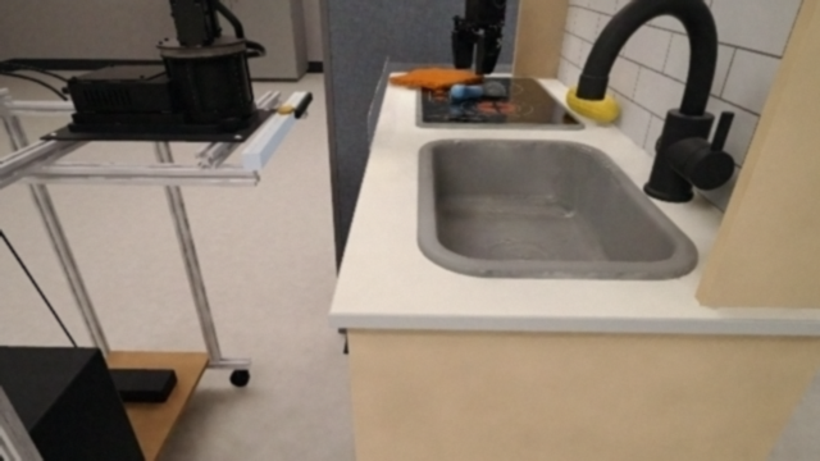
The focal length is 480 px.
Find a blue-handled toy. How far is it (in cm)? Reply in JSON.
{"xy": [493, 87], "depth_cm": 64.1}
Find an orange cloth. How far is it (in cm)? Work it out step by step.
Location: (433, 76)
Opposite edges: (396, 75), (473, 82)
Size in the image = √((473 - 396)² + (82 - 75)²) = 77 px
True size ≈ 12.2 cm
Distance from the camera = focal length · true size / size in the image = 480 · 12.2 / 77 = 76.1 cm
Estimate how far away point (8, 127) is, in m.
0.79
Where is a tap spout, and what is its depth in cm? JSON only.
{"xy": [701, 82], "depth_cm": 33.2}
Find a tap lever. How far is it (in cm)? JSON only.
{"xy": [705, 167], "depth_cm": 32.1}
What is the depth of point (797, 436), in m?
0.98
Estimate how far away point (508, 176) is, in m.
0.49
